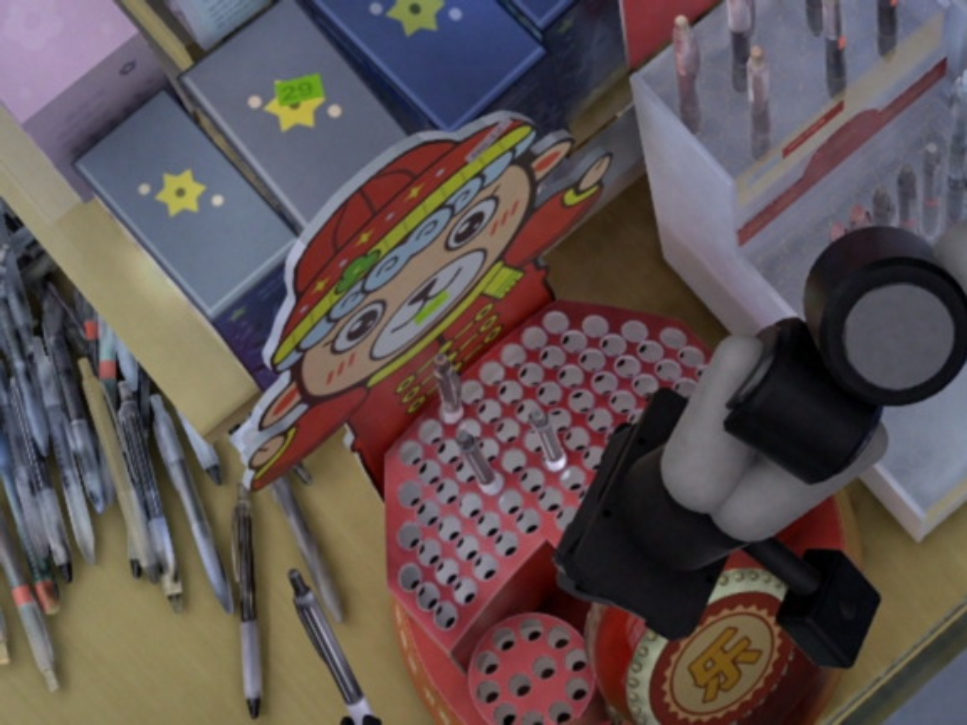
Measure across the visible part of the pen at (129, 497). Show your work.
Physical size ≈ 14.4 cm
Opposite edges: (85, 357), (157, 583)
Size in the image = √((157 − 85)² + (583 − 357)²) = 237 px
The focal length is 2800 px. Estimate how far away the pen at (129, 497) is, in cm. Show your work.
Depth = focal length × physical size / size in the image = 2800 × 14.4 / 237 = 170.1 cm
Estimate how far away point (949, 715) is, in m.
2.393
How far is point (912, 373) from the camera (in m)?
1.142
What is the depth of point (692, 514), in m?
1.223
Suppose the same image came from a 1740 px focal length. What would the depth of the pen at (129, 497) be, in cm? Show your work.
Depth = focal length × physical size / size in the image = 1740 × 14.4 / 237 = 105.7 cm
